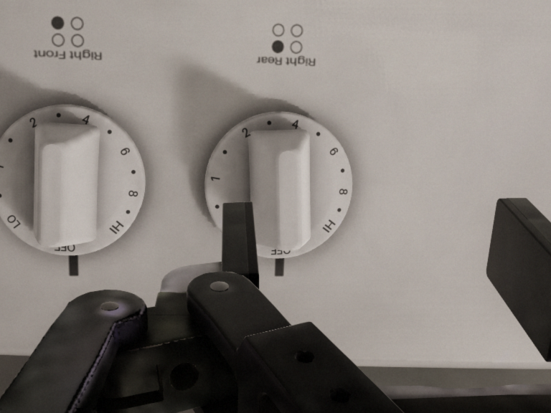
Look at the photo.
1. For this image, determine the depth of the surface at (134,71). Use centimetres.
roughly 23.3 centimetres
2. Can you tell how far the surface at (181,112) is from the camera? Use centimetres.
roughly 23.8 centimetres
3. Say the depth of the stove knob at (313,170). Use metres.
roughly 0.238 metres
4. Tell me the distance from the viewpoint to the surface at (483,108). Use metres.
roughly 0.249 metres
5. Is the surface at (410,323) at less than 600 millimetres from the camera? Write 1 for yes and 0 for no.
1
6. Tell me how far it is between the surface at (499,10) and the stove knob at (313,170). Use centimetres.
roughly 8.6 centimetres
